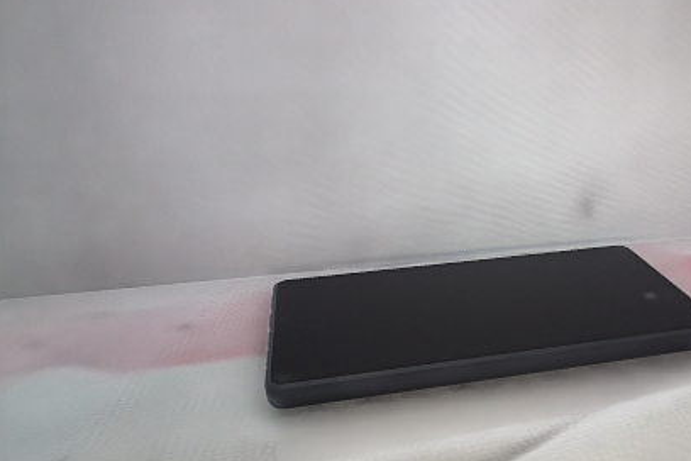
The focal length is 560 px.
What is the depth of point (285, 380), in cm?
17.0
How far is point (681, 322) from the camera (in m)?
0.195
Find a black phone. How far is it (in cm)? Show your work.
Pixel: (463, 316)
Edges: (267, 347), (679, 288)
Span in pixels = √((679 − 267)² + (347 − 288)²) = 416 px
True span ≈ 15.5 cm
Depth = focal length × true span / span in pixels = 560 × 15.5 / 416 = 20.9 cm
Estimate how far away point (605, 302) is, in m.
0.208
